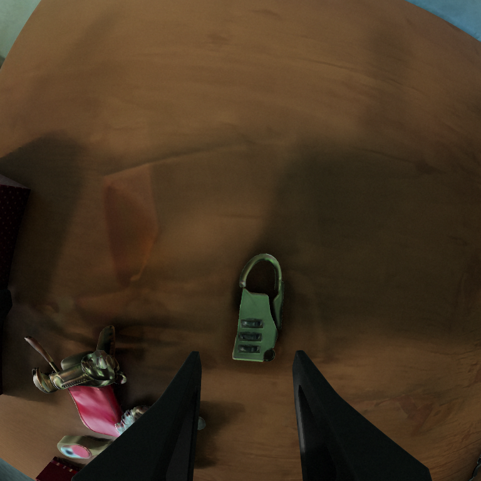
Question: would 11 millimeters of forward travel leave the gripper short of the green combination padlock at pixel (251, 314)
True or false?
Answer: true

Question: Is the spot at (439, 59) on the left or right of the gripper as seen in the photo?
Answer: right

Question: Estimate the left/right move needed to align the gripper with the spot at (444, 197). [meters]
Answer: right by 0.131 meters

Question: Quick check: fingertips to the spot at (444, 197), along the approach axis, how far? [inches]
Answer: roughly 2.5 inches

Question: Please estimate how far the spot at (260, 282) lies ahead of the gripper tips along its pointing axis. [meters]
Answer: roughly 0.040 meters

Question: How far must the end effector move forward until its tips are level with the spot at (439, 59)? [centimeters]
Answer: roughly 12.1 centimeters

